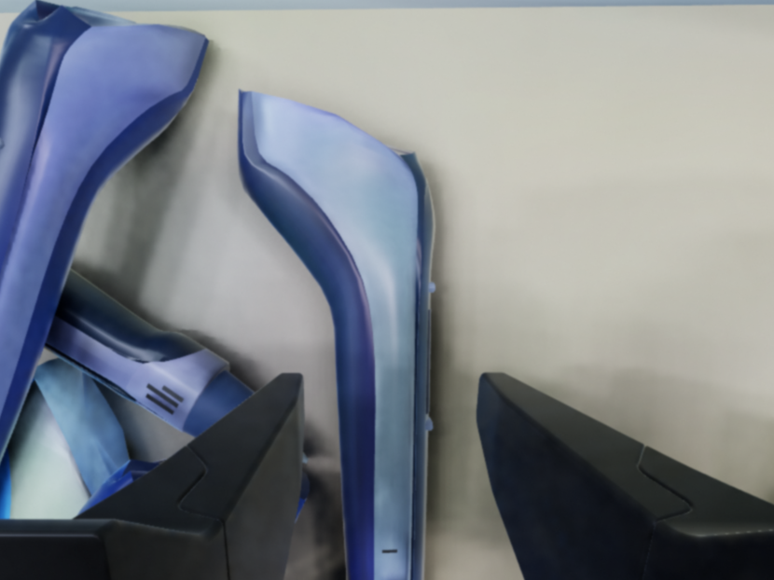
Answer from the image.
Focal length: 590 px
(1) In camera terms, does the TCP go up or down to point at the spot at pixel column 762, row 153? Use a full sentence.
Solution: Judging by the wrist camera, the tool tip reaches alignment with the spot at pixel column 762, row 153 by moving up.
(2) I need to line up with the spot at pixel column 762, row 153. How far sideways (inches)? Use a full sentence.
Solution: The lateral shift required before the jaws line up with the spot at pixel column 762, row 153 is 3.6 inches right.
(3) wrist camera: gripper needs up or down to point at the spot at pixel column 112, row 89? Use a full sentence.
Solution: Per the wrist feed, pointing the jaws at the spot at pixel column 112, row 89 needs a move up.
